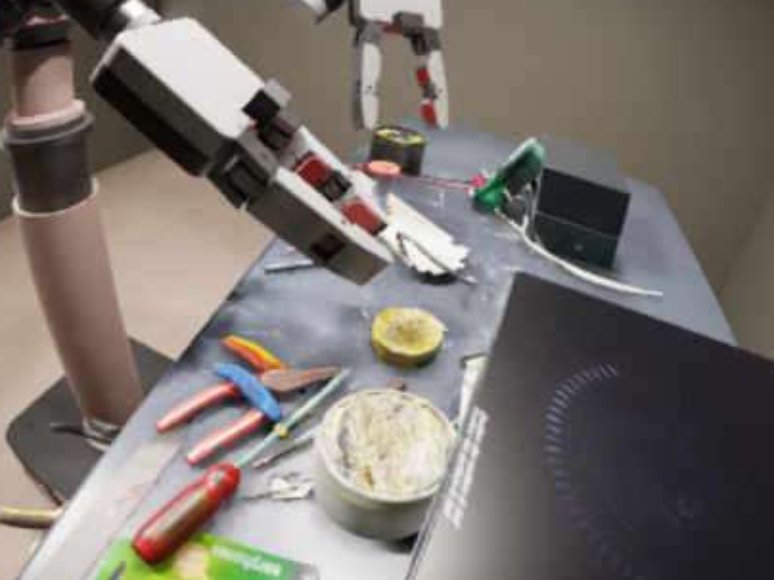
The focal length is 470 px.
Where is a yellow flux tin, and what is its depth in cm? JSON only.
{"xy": [416, 343], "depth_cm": 44.5}
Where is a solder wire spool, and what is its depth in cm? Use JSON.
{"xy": [382, 177], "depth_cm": 63.9}
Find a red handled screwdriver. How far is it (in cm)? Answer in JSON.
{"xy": [167, 531], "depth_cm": 23.4}
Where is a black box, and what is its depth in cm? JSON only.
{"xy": [568, 213], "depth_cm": 66.5}
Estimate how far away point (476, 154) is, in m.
1.058
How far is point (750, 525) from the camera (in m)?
0.189
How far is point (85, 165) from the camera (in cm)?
59.7
